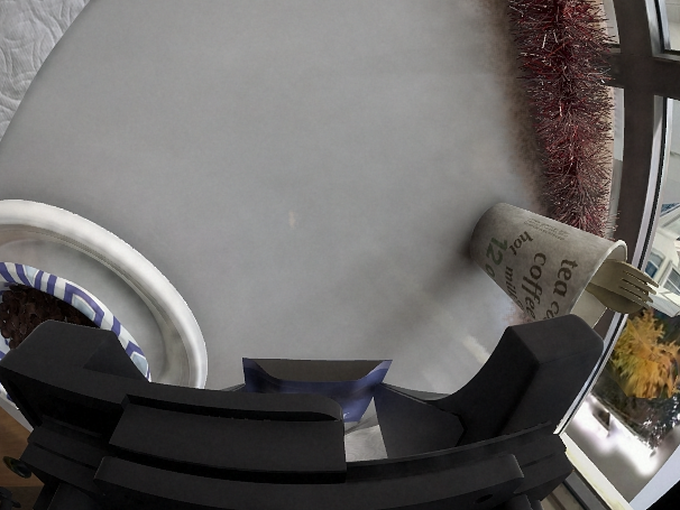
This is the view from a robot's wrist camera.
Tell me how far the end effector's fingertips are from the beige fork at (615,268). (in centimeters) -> About 22.3 cm
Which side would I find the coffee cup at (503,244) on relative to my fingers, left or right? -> Right
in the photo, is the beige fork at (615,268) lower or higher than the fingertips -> Higher
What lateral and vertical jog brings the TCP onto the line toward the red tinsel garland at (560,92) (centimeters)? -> Right 19.8 cm, up 15.7 cm
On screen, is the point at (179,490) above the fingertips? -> No
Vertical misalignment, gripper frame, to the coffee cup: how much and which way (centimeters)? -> Up 3.8 cm
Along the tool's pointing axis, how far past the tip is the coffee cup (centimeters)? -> About 8.7 cm
